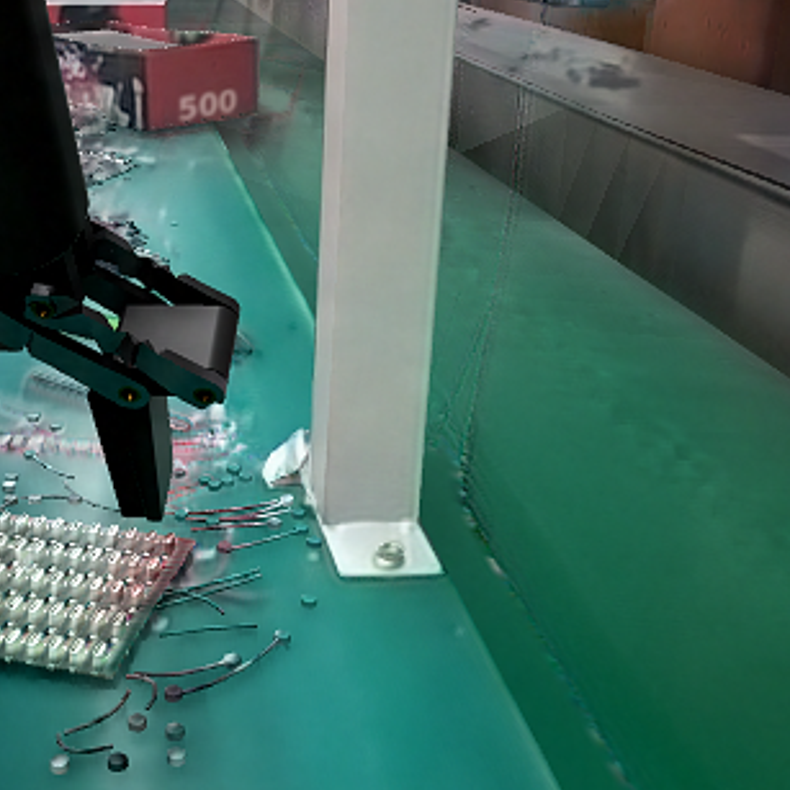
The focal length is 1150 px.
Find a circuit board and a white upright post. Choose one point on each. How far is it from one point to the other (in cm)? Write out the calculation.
Circuit board: at (3, 587), depth ≈ 41.7 cm
White upright post: at (361, 418), depth ≈ 44.7 cm
Offset in the image plane ≈ 14.5 cm
Depth offset = 44.7 - 41.7 = 3.0 cm
Straight-line distance = √(offset in the image plane² + depth offset²) = √(14.5² + 3.0²) = 14.8 cm
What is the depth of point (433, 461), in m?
0.887
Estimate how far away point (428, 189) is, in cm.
41.7
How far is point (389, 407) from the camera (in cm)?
44.7
